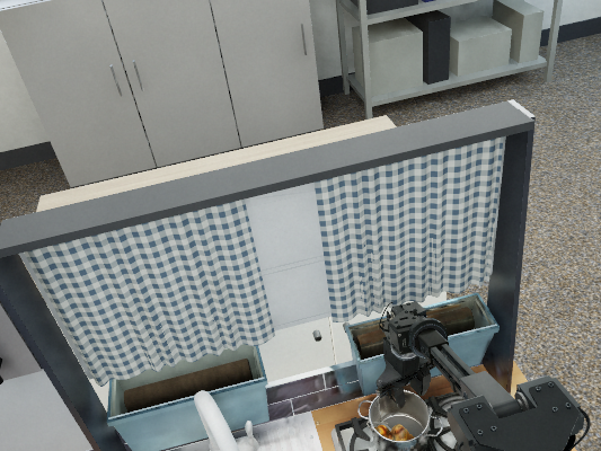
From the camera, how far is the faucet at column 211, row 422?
about 755mm
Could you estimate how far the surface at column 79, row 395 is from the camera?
about 797mm
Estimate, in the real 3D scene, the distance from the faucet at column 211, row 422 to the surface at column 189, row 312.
about 154mm
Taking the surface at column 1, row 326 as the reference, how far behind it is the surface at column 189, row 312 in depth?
about 150mm
